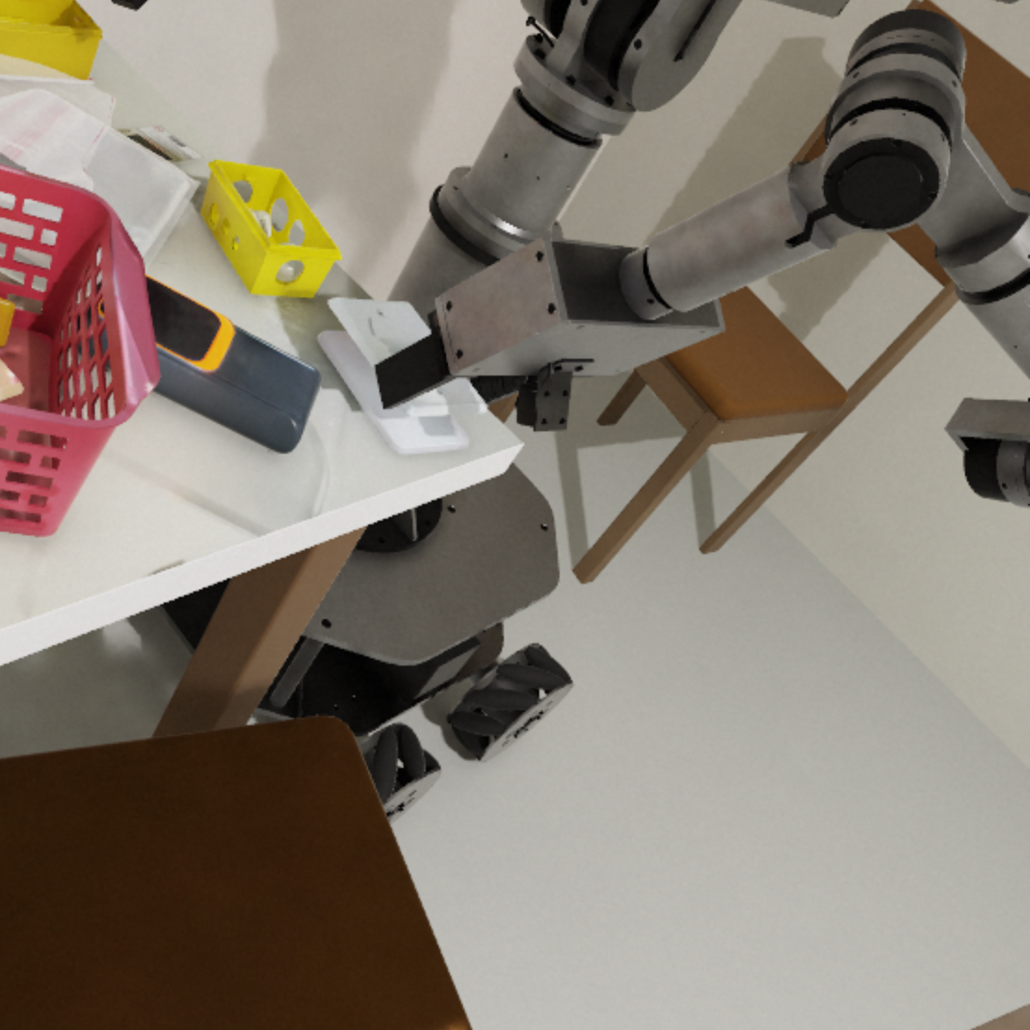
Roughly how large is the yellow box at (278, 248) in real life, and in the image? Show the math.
Actual span ≈ 11.3 cm
Edge pixels: (215, 160), (313, 297)
Span in pixels = √((313 - 215)² + (297 - 160)²) = 168 px
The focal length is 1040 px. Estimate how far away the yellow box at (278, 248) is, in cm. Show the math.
Depth = focal length × actual span / span in pixels = 1040 × 11.3 / 168 = 70.0 cm
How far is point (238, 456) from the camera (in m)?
0.60
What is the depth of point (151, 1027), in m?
0.66
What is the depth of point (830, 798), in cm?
185.0
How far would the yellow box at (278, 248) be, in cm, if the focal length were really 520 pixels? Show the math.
Depth = focal length × actual span / span in pixels = 520 × 11.3 / 168 = 35.0 cm
